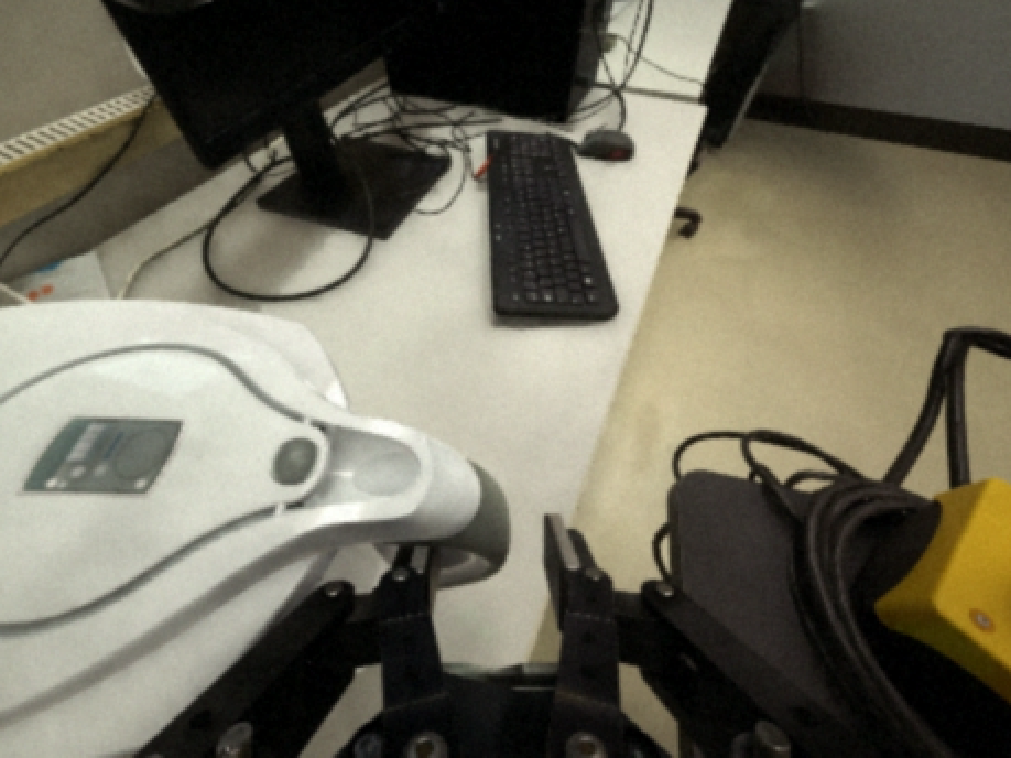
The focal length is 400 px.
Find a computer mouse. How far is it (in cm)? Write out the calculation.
Pixel: (593, 148)
Opposite edges: (579, 146), (633, 146)
Apparent size = 633 − 579 = 54 px
Real size ≈ 9.4 cm
Depth = focal length × real size ÷ apparent size = 400 × 9.4 ÷ 54 = 69.6 cm
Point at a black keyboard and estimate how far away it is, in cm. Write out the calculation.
Pixel: (534, 225)
Opposite edges: (489, 228), (594, 224)
Apparent size = √((594 − 489)² + (228 − 224)²) = 105 px
Real size ≈ 16.0 cm
Depth = focal length × real size ÷ apparent size = 400 × 16.0 ÷ 105 = 61.0 cm
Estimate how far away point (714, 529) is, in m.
0.248
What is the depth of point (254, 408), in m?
0.129
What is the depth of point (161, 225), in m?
0.625
